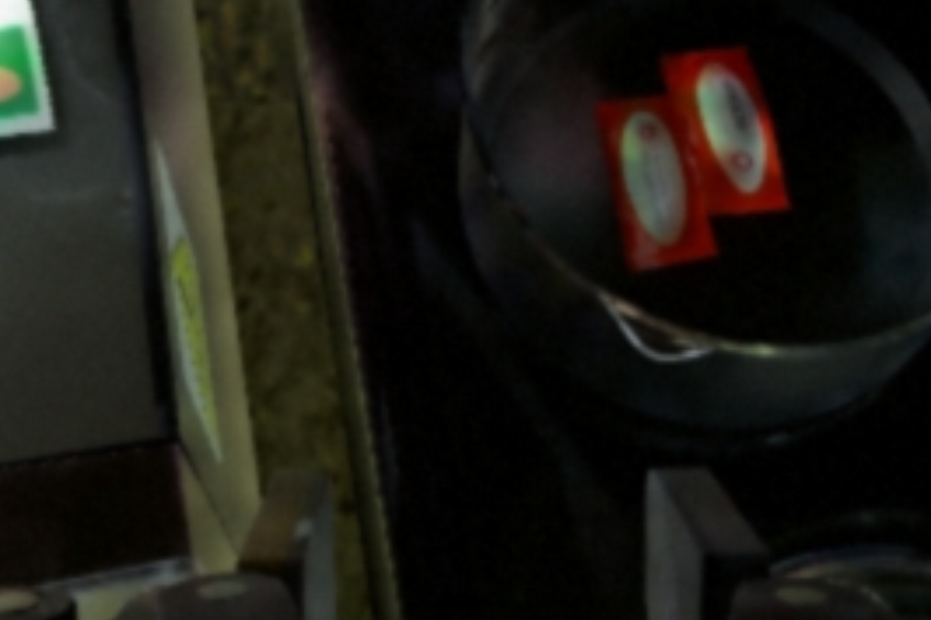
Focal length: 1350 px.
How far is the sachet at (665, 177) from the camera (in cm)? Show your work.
Physical span: about 3.4 cm
Edge pixels: (613, 188), (696, 171)
Apparent span = sqrt((696 - 613)^2 + (188 - 171)^2) = 85 px
Depth = focal length * physical span / apparent span = 1350 * 3.4 / 85 = 54.0 cm
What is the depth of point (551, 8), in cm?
54.6
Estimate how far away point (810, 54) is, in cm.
55.5
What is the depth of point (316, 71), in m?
0.562
